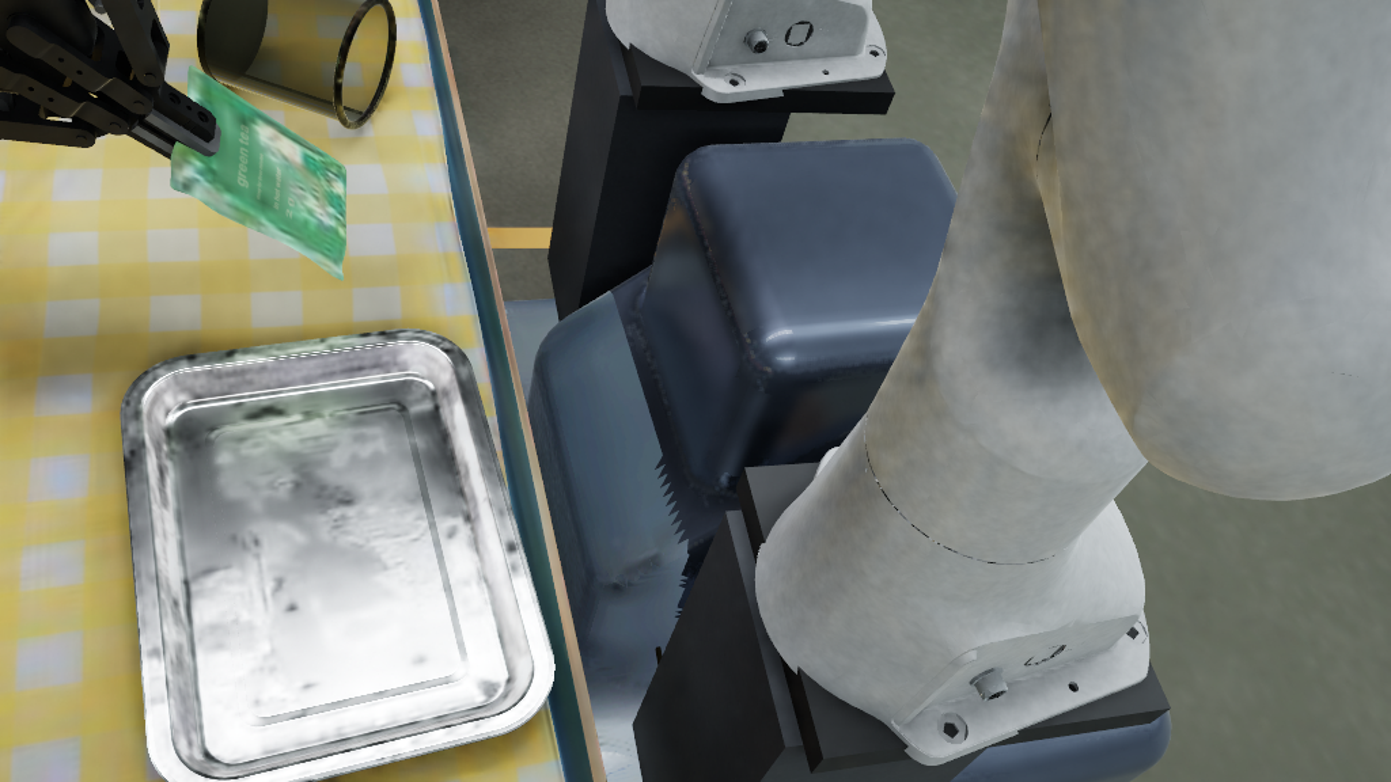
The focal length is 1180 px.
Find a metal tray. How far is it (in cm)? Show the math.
Pixel: (368, 645)
Edges: (134, 582), (520, 535)
Apparent size = √((520 - 134)² + (582 - 535)²) = 389 px
Physical size ≈ 18.5 cm
Depth = focal length × physical size / apparent size = 1180 × 18.5 / 389 = 56.1 cm
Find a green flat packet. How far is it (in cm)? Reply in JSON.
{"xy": [242, 186], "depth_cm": 60.6}
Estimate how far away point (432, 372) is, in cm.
68.7
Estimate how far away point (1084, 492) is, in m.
0.46
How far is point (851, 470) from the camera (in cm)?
54.9
